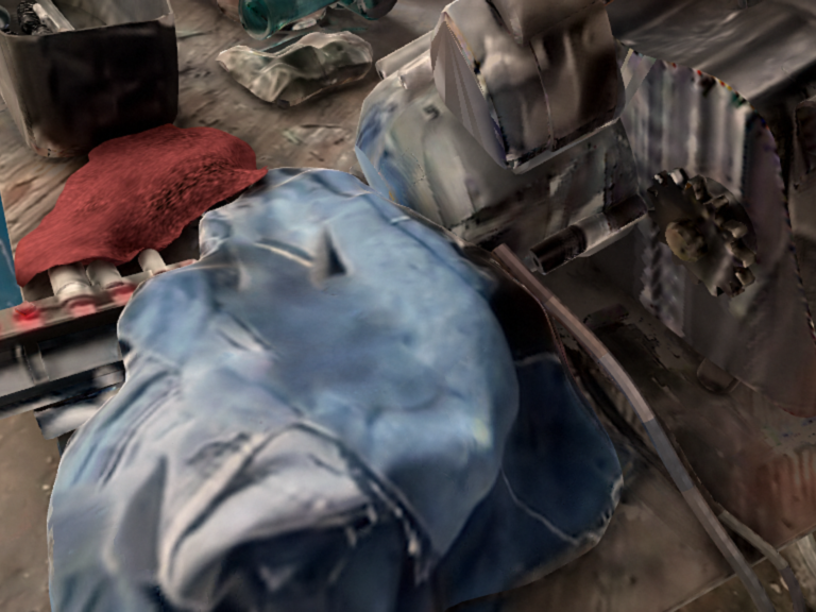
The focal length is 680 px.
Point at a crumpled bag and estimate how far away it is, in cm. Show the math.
Location: (338, 61)
Endpoints: (236, 80), (371, 57)
Size in the image = √((371 - 236)² + (80 - 57)²) = 137 px
True size ≈ 12.3 cm
Distance from the camera = focal length · true size / size in the image = 680 · 12.3 / 137 = 61.1 cm
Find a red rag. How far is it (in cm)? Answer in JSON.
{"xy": [90, 210], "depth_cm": 40.4}
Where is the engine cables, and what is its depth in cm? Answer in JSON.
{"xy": [729, 550], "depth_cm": 31.2}
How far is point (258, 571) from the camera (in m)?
0.226
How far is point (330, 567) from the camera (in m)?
0.232
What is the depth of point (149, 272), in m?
0.381
